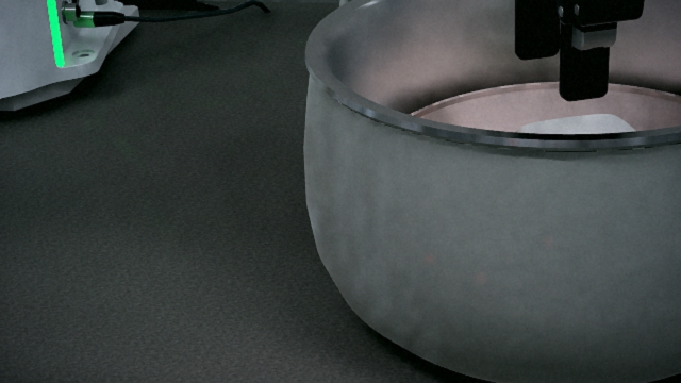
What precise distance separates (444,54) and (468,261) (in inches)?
8.42

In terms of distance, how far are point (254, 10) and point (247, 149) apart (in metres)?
0.30

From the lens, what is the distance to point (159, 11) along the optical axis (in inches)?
43.25

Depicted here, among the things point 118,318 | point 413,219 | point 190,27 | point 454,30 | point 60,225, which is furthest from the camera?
point 190,27

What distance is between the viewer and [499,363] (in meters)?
0.53

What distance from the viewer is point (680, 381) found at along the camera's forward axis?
0.56 m

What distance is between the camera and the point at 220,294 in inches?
25.73

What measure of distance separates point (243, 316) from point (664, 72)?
0.887ft

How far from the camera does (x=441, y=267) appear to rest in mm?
518

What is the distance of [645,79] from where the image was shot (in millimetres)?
691

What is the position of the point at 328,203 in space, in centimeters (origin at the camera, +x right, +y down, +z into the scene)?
(-0.6, 0.6, 56.4)

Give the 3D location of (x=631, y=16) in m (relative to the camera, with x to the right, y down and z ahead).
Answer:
(0.124, -0.074, 0.520)

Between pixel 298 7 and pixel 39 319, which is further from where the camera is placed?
pixel 298 7

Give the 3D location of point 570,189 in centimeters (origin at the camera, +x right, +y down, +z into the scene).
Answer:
(9.2, -0.1, 48.7)

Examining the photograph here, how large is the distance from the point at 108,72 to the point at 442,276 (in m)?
0.52

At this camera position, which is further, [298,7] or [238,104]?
[298,7]

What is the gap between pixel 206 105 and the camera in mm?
892

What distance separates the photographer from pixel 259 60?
3.185 feet

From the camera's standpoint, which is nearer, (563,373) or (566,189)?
(566,189)

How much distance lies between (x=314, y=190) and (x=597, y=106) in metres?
0.20

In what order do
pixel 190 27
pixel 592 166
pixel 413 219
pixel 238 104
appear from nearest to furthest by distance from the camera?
pixel 592 166 → pixel 413 219 → pixel 238 104 → pixel 190 27

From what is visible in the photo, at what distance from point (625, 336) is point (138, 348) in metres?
0.24

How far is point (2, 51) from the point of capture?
0.87m
